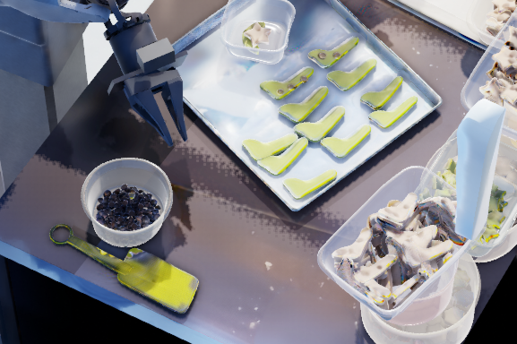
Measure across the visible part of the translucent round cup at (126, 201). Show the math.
Actual size ≈ 11.5 cm
Opposite edges: (90, 219), (169, 180)
Apparent size = √((169 − 90)² + (219 − 180)²) = 88 px
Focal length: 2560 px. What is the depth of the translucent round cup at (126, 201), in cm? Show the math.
Depth = focal length × actual size / apparent size = 2560 × 11.5 / 88 = 334.5 cm
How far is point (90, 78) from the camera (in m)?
4.792
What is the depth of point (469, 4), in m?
3.446
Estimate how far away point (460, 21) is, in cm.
343.4
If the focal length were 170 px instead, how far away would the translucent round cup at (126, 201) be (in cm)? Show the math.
Depth = focal length × actual size / apparent size = 170 × 11.5 / 88 = 22.2 cm
